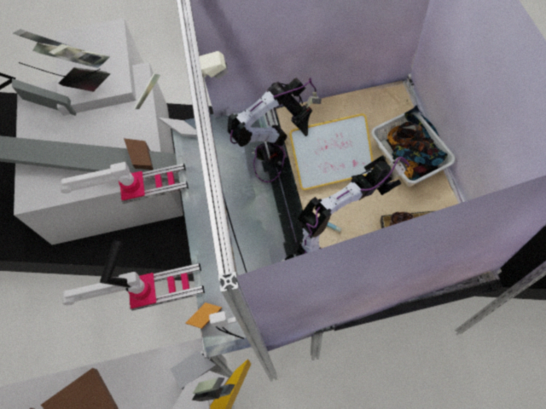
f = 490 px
i need the depth for the white plastic basket at (430, 130) -> About 2.30 m.
What is the distance between the camera and the orange block at (202, 319)? -> About 2.05 m.
what depth is the white slab at (184, 130) at -> About 2.48 m.
Please tell me the depth of the whiteboard at (324, 144) as seen from the camera. -> About 2.23 m.
At what distance from the camera does the dark blue patterned tie at (422, 156) appear? -> About 2.24 m.
